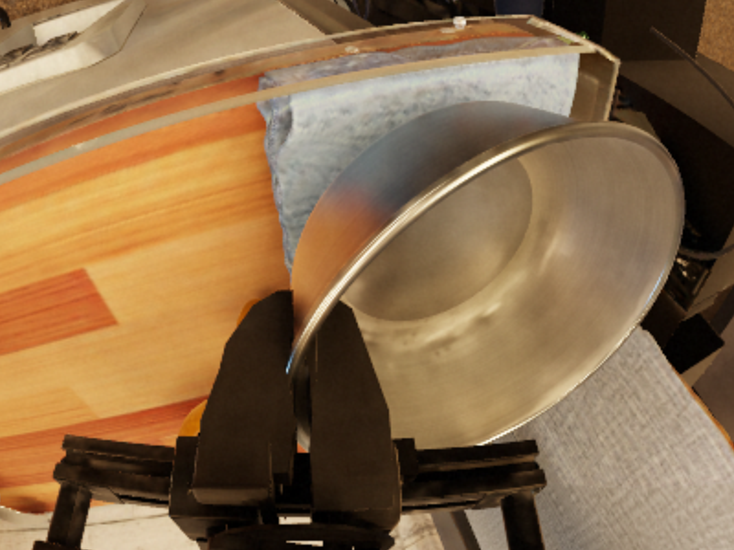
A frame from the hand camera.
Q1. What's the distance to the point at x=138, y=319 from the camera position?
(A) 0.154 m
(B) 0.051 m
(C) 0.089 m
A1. (A) 0.154 m

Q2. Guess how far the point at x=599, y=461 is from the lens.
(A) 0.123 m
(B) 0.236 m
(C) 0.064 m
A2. (B) 0.236 m

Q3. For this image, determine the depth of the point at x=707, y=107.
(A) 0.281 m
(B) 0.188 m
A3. (A) 0.281 m

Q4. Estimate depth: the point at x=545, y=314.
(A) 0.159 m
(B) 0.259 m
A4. (A) 0.159 m

